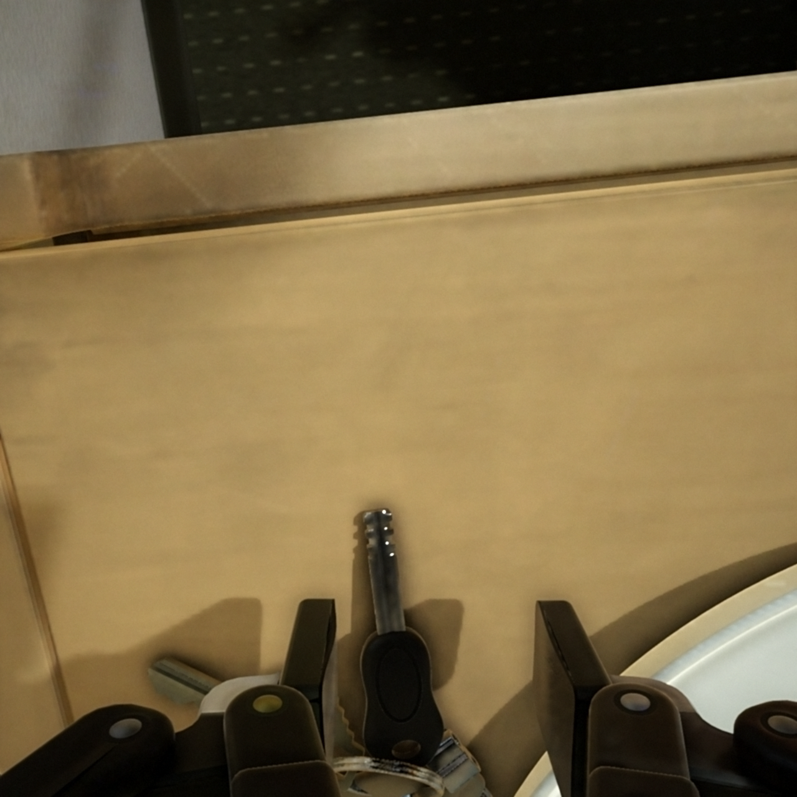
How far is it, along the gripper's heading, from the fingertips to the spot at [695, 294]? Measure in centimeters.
Approximately 1.4 centimeters.

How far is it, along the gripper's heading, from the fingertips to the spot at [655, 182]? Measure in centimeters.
Approximately 4.8 centimeters.

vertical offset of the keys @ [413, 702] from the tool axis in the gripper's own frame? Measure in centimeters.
Down by 2.1 centimeters.

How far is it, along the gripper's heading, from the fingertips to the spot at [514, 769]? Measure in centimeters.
Approximately 3.0 centimeters.

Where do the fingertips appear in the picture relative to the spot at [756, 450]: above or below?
Below.

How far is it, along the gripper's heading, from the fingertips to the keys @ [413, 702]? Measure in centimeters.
Approximately 1.4 centimeters.

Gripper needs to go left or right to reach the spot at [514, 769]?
Right.

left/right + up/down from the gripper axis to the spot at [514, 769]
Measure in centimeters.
Right by 2.1 centimeters, then down by 4.7 centimeters.

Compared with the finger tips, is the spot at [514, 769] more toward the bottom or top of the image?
Bottom.

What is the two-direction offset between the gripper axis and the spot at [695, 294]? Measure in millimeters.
Right by 52 millimeters, then up by 67 millimeters.

